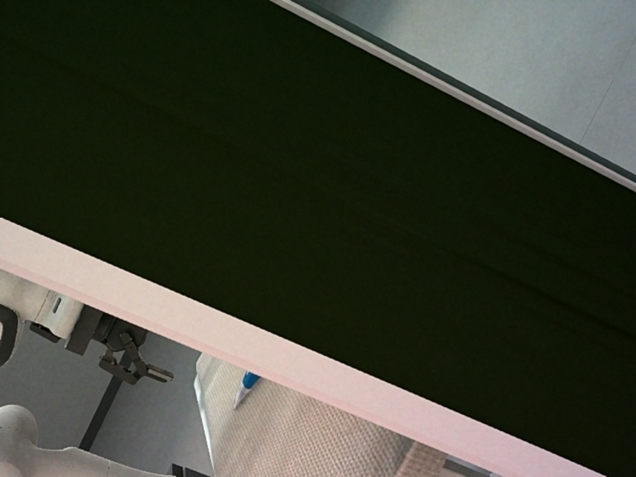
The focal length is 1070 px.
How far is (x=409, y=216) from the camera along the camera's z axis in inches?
43.24

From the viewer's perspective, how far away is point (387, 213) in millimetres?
1084

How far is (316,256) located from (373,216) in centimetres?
11.5

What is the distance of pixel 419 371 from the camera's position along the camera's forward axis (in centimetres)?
93.6

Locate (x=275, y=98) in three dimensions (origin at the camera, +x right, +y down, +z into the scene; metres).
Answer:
(-0.045, -0.147, 1.123)

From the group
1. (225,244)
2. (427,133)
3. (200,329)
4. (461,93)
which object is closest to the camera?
(200,329)

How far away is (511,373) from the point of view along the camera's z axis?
1.001 m

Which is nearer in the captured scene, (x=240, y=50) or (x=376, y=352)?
(x=376, y=352)

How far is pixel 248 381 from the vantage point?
1988 millimetres

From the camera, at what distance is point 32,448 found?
202.5 centimetres

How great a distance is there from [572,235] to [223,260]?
0.511 metres

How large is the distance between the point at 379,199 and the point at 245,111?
0.163m

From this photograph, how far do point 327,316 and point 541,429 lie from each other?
0.224m

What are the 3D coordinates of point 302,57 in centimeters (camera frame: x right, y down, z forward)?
(-1.7, -20.6, 121.4)

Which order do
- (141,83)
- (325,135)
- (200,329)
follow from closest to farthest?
(200,329) → (141,83) → (325,135)

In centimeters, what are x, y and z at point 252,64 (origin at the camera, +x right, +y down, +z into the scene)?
(-7.1, -18.7, 114.8)

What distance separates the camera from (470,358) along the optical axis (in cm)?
98.5

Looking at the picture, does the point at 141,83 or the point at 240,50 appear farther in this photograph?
the point at 240,50

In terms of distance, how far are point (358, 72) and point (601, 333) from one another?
1.341 ft

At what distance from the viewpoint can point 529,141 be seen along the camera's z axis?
1.361m

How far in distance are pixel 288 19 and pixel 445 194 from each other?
0.288 metres

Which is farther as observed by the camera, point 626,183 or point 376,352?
point 626,183

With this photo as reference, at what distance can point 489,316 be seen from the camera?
104.8 cm
